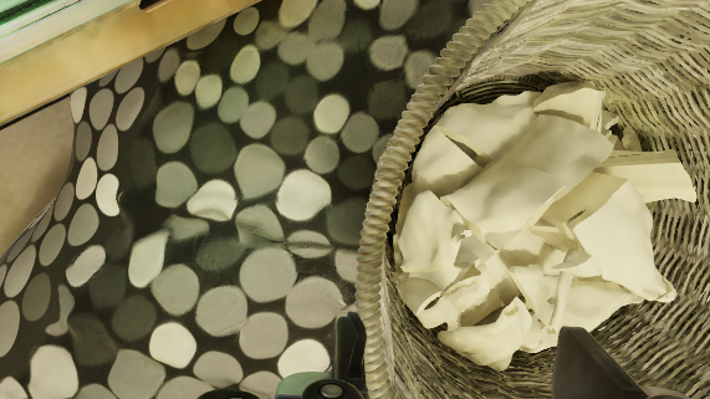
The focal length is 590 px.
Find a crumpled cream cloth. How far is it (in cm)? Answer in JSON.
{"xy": [542, 226], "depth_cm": 36.6}
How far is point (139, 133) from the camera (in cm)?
51.8
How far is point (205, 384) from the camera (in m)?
0.499
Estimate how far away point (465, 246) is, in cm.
38.1
